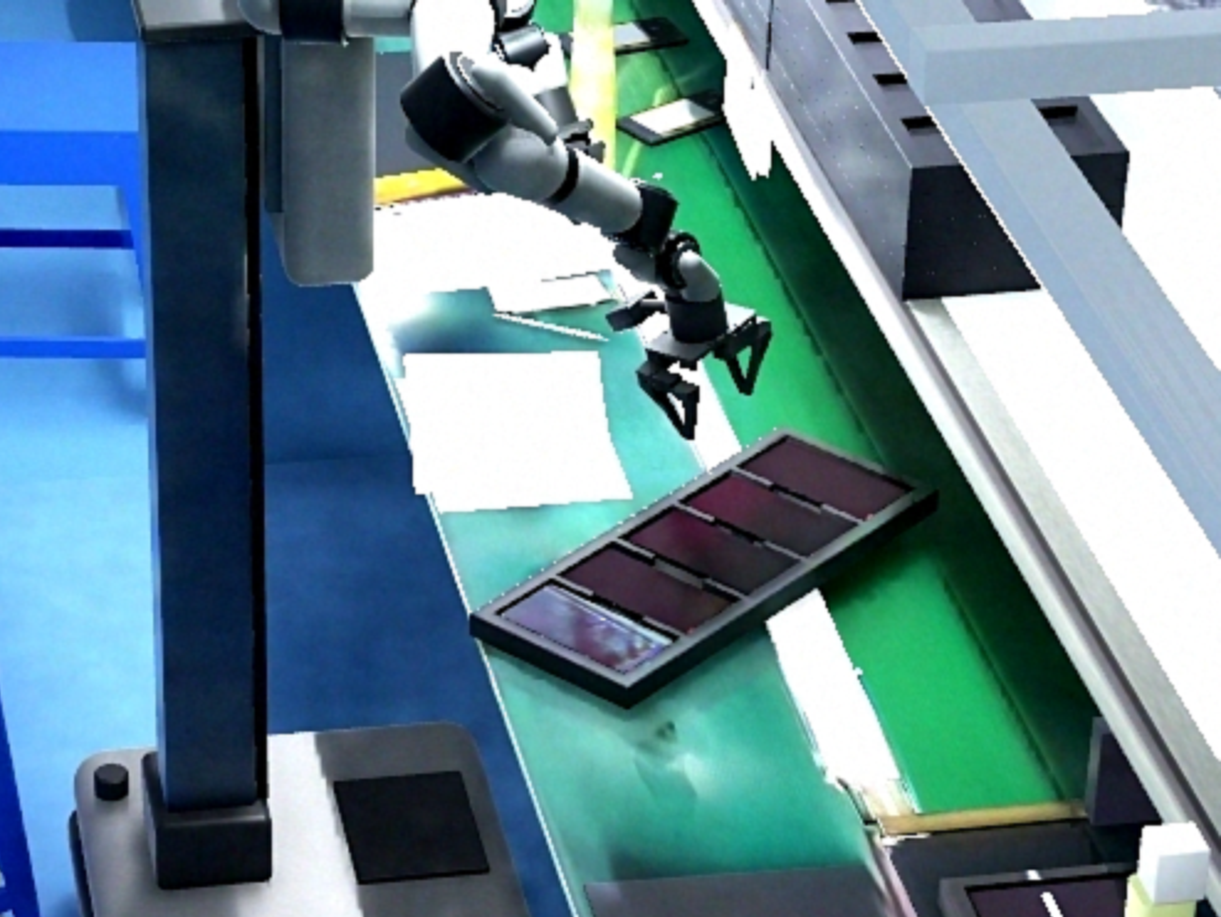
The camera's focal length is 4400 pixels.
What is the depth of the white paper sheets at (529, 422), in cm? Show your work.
Physical size: about 20.8 cm
Edges: (410, 422), (605, 422)
Apparent size = 605 - 410 = 195 px
Distance = focal length * physical size / apparent size = 4400 * 20.8 / 195 = 469.3 cm
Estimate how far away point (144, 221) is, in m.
4.523
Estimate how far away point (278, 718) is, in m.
5.516
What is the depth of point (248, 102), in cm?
441.9
